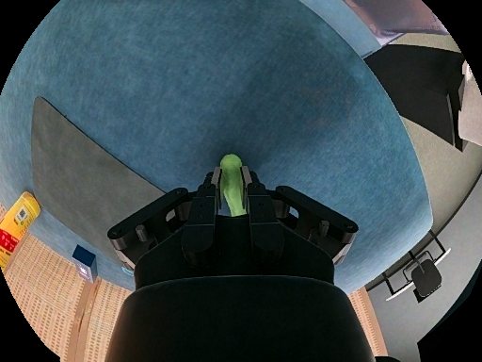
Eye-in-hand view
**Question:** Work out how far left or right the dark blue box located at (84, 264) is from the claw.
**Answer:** Left 32.8 centimetres

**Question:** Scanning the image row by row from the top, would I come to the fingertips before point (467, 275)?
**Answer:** Yes

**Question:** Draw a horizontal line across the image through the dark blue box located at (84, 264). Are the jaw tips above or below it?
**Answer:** Above

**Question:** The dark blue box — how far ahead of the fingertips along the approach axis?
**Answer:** 1.9 centimetres

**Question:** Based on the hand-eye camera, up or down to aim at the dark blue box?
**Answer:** Down

